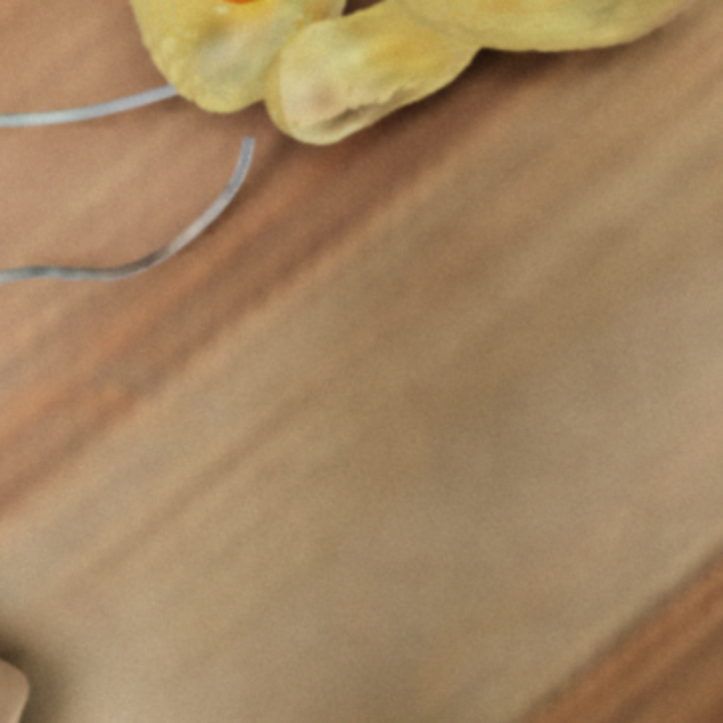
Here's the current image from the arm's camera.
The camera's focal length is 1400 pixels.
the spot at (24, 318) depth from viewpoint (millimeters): 176
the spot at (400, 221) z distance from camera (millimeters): 176
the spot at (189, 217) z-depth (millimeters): 176
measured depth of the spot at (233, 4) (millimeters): 151
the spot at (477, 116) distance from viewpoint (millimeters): 175
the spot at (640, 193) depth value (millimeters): 176
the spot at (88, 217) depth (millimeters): 176
